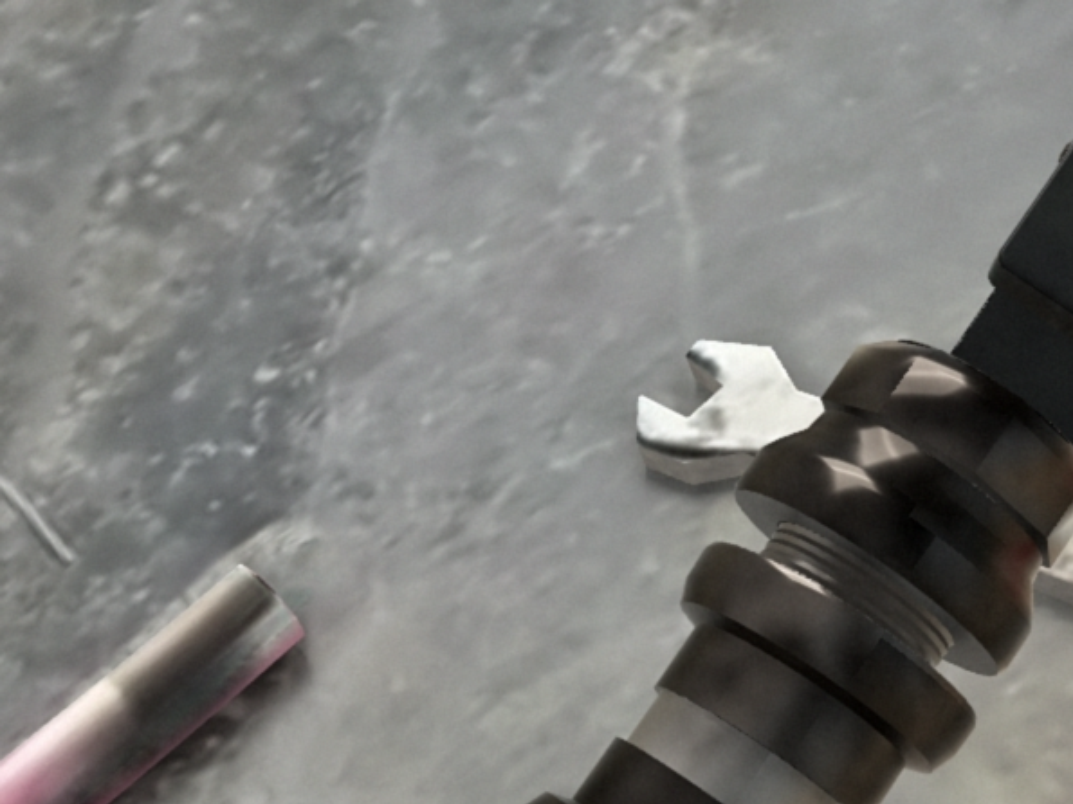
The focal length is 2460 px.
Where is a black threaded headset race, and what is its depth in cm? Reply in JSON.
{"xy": [967, 539], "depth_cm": 27.8}
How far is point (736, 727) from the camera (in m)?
0.278
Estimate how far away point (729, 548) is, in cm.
28.6
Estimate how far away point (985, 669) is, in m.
0.294
